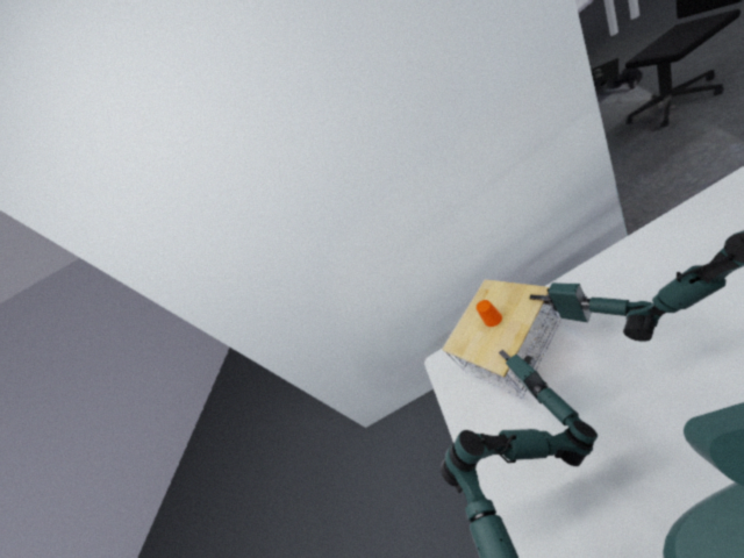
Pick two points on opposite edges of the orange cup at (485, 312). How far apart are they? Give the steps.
True size ≈ 10.0 cm
Edges: (477, 304), (498, 324)
Size in the image = √((498 - 477)² + (324 - 304)²) = 29 px
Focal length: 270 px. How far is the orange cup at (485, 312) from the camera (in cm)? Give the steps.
Distance = focal length × true size / size in the image = 270 × 10.0 / 29 = 93.1 cm
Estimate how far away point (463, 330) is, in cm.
105.7
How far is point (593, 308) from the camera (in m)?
0.801
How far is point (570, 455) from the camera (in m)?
0.650
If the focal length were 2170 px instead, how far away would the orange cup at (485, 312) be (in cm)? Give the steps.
Distance = focal length × true size / size in the image = 2170 × 10.0 / 29 = 748.3 cm
